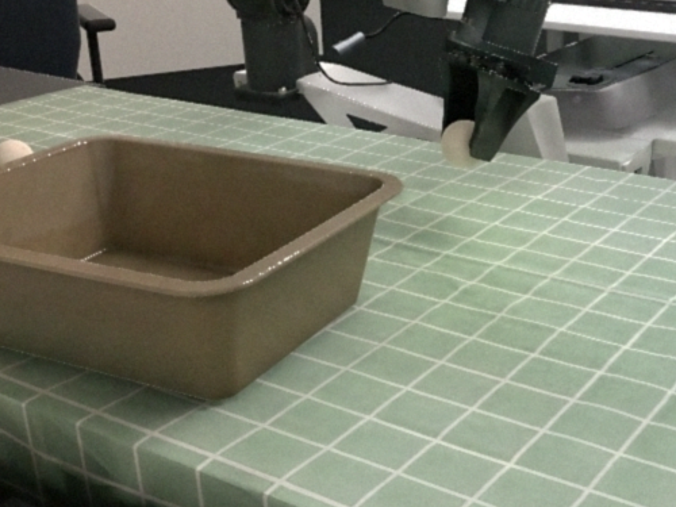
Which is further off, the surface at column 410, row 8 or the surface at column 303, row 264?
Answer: the surface at column 410, row 8
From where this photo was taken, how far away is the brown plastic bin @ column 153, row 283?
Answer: 608 mm
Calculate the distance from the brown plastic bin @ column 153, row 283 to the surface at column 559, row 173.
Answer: 545 mm
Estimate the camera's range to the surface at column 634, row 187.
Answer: 987 mm
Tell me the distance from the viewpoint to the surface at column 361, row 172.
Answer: 777 mm
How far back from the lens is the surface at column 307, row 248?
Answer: 646 mm
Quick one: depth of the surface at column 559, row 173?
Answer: 1036 mm
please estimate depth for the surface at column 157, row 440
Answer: 624 mm
